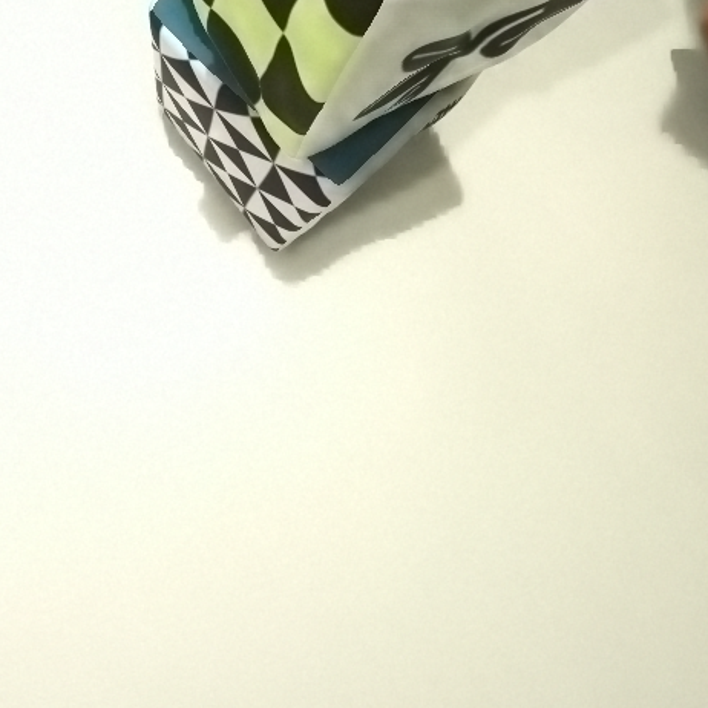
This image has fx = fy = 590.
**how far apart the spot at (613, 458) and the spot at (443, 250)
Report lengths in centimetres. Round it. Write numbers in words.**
nine centimetres

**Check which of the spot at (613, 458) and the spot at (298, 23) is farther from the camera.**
the spot at (613, 458)

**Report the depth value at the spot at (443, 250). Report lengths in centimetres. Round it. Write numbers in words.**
twenty-five centimetres

